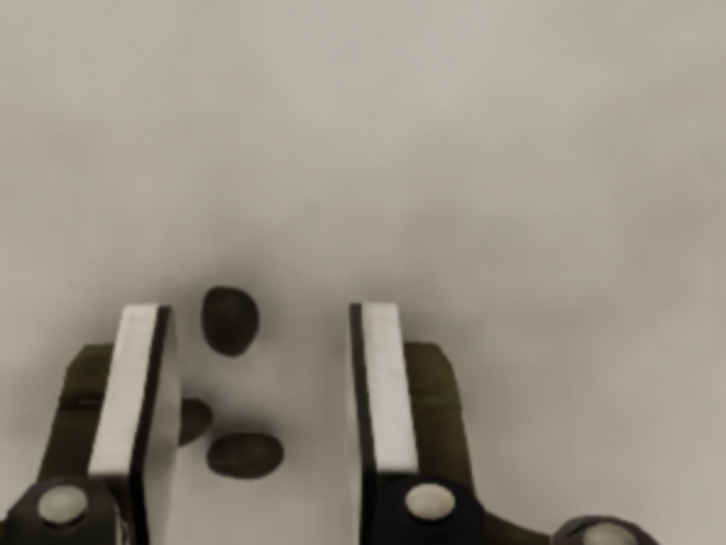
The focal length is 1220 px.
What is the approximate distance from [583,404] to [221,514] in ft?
0.206

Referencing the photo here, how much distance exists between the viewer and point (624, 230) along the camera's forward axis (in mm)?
181

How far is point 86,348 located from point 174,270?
0.068 feet

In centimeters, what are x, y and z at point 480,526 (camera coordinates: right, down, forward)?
(1.2, 2.7, 13.2)

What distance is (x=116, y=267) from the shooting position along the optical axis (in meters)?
0.179

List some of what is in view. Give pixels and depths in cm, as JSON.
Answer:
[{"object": "coffee bean", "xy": [231, 328], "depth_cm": 17.9}]

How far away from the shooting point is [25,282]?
17.9cm

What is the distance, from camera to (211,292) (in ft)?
0.586

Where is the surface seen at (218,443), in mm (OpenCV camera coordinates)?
(-23, 27, 193)

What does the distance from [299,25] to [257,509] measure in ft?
0.282

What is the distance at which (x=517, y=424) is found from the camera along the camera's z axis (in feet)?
0.653

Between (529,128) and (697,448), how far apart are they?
0.067m

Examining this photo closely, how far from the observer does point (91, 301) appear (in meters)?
0.182

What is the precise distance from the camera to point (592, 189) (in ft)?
0.579

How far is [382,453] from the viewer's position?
14.3 cm
